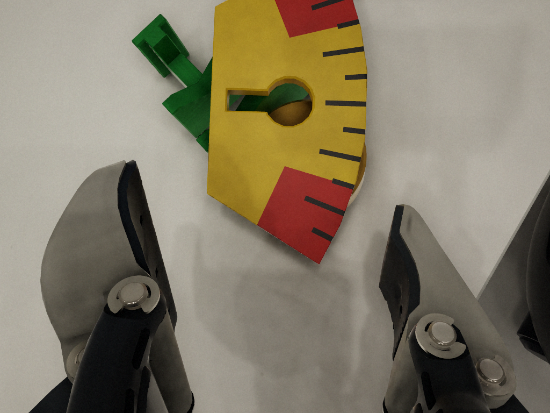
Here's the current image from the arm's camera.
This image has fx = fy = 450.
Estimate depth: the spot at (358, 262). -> About 15.2 cm
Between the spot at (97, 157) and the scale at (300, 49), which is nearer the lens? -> The scale at (300, 49)
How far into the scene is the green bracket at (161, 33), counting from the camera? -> About 15.2 cm
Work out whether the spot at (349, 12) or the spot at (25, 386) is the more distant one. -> The spot at (25, 386)
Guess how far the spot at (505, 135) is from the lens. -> About 15.2 cm
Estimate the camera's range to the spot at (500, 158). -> About 15.1 cm
